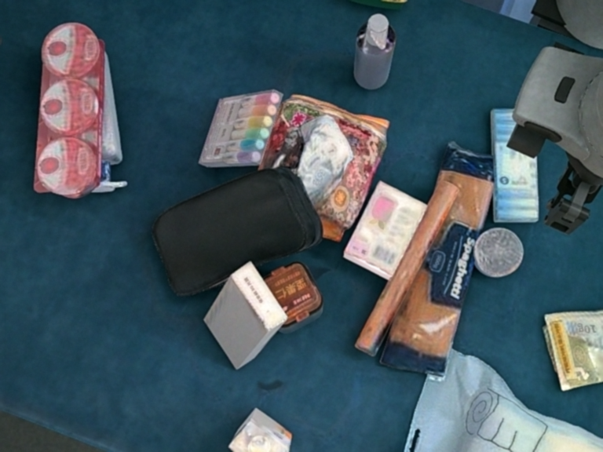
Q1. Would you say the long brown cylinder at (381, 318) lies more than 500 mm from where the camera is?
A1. yes

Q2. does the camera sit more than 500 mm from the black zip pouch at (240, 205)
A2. yes

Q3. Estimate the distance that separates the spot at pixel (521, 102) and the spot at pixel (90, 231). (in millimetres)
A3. approx. 653 mm

